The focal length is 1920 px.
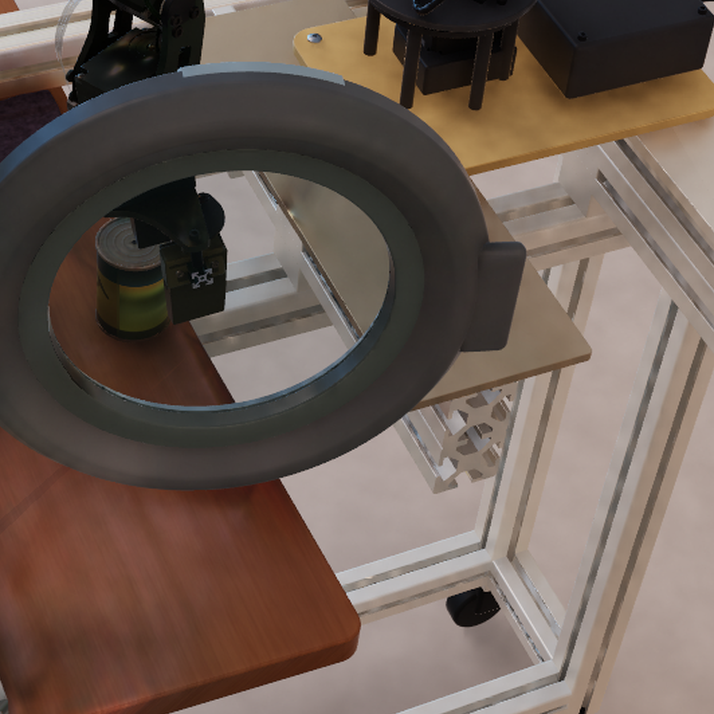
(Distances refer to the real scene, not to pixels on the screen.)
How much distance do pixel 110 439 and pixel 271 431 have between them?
0.236 ft

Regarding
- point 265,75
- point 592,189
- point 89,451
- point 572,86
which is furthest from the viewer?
point 592,189

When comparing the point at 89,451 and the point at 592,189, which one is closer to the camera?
the point at 89,451

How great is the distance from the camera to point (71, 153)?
0.719m

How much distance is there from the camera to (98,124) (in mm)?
717

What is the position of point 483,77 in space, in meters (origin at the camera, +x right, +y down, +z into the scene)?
(0.070, -0.154, 1.052)

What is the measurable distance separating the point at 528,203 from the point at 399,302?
1.330 ft

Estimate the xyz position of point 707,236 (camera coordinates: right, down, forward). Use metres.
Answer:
(0.193, -0.066, 1.056)

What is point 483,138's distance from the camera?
3.519 feet

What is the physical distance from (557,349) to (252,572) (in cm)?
19.1

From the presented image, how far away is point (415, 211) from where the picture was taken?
77.2 centimetres

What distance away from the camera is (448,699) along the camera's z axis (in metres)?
1.656

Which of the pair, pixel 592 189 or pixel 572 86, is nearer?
pixel 572 86

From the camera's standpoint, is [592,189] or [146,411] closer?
[146,411]

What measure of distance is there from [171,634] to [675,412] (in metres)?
0.581

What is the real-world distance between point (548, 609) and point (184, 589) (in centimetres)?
82.5

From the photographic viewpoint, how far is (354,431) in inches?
33.66

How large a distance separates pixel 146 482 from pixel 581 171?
1.449ft

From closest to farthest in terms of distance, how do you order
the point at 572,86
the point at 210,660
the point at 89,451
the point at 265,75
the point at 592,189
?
the point at 265,75, the point at 89,451, the point at 210,660, the point at 572,86, the point at 592,189

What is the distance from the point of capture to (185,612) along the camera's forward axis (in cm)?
94.6

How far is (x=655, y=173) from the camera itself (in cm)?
110.6

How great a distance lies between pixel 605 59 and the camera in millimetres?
1068

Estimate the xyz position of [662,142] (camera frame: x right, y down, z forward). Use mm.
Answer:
(175, -123, 1096)
